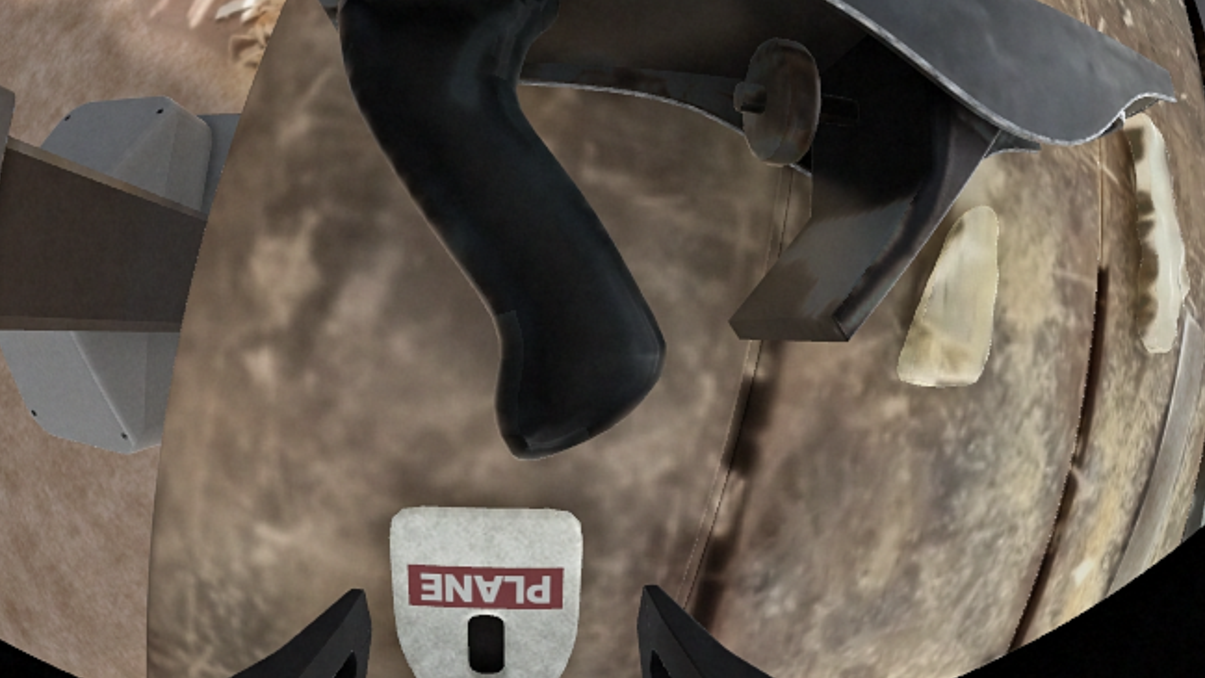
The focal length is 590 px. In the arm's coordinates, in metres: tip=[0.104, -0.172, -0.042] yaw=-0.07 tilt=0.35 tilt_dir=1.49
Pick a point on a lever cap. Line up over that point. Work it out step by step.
Lever cap: pixel (489, 600)
Spot straight below the gripper: (503, 600)
Error right in the image ≈ -0.003 m
Error up in the image ≈ 0.000 m
Image right, in the arm's axes = (cos(yaw), sin(yaw)) = (cos(-0.07), sin(-0.07)) = (0.998, -0.070)
Image up, in the arm's axes = (-sin(yaw), cos(yaw)) = (0.070, 0.998)
Move = error right * image right + error up * image up = -0.003 * (0.998, -0.070) + 0.000 * (0.070, 0.998) = (-0.003, 0.000) m
Target = tip + move = (0.104, -0.172) + (-0.003, 0.000) = (0.101, -0.172) m
Length of the move = sqrt((-0.003)^2 + 0.000^2) = 0.003 m
Already lined up (within 0.02 m)? 0.003 < 0.02, so yes
